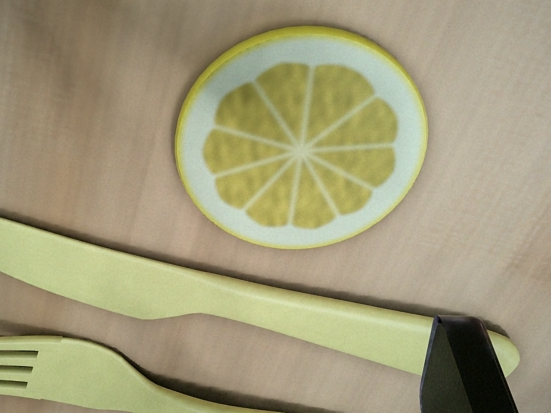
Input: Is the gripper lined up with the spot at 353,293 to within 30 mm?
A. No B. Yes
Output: A
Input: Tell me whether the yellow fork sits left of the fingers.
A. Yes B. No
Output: A
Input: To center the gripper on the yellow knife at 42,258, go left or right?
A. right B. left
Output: B
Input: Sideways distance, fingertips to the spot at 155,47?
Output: Left by 10 mm.
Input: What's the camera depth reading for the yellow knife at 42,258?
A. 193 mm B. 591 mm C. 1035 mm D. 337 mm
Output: A
